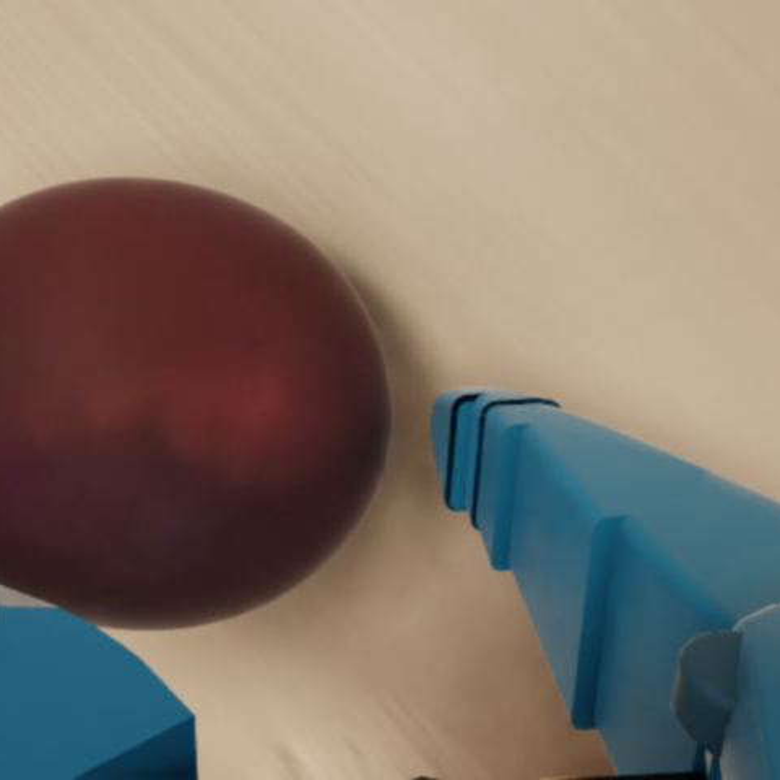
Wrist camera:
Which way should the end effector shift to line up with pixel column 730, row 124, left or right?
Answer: Right.
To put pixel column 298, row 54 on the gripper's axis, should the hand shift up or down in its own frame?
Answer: Up.
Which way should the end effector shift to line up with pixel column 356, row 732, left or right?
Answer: Right.
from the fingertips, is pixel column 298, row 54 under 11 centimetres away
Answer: Yes.
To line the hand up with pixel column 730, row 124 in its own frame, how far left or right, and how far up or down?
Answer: Right: 4.6 centimetres and up: 3.3 centimetres.
